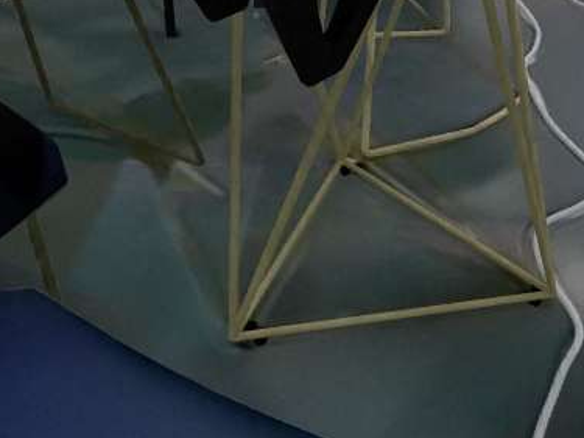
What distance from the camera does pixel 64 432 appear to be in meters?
0.408

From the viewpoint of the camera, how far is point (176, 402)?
425 millimetres

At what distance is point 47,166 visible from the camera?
59.6cm

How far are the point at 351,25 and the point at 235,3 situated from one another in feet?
0.165

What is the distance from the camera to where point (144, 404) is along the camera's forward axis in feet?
1.389

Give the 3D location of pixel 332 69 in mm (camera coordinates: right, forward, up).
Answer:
(12, 202, 44)

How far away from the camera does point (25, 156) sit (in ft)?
1.888

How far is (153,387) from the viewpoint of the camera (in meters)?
0.434

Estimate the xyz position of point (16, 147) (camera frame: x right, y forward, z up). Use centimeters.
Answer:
(-21.2, 57.3, 5.8)

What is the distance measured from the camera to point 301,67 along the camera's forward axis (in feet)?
0.627

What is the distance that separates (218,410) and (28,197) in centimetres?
27.0

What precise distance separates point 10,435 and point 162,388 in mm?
80

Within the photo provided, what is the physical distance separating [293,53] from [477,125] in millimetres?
1145

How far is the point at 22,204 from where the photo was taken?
0.587 m

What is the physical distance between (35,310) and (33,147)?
16.7 cm

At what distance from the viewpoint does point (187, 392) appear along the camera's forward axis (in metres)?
0.433

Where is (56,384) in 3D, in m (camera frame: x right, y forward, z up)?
(-0.133, 0.430, -0.094)
